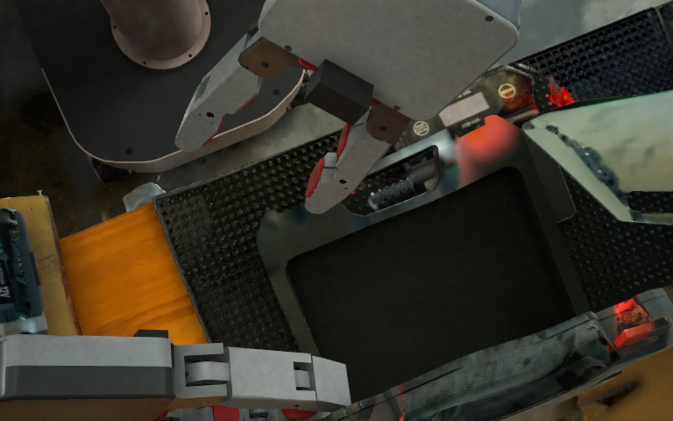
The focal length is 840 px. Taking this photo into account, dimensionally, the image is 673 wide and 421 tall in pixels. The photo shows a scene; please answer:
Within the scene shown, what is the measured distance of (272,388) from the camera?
0.597 metres

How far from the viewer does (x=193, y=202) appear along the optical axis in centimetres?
89.8

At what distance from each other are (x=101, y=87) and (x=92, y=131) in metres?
0.087

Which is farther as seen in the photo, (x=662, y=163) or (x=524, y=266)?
(x=524, y=266)

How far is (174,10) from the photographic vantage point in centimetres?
136.3

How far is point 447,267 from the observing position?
0.885 meters

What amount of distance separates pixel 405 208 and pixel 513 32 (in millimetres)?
335

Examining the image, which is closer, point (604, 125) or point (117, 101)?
point (604, 125)

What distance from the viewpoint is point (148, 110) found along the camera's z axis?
1627 mm

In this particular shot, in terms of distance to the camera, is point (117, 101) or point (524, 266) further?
point (117, 101)

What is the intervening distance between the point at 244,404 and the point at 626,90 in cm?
60.1

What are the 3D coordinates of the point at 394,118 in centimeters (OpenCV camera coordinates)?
(4.3, -6.7, 61.7)

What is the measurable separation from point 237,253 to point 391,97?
358 mm

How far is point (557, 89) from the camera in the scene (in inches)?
37.30

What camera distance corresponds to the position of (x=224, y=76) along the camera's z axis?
614mm

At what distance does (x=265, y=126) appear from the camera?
1789mm

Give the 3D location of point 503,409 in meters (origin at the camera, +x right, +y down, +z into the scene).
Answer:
(0.131, 0.155, 0.657)
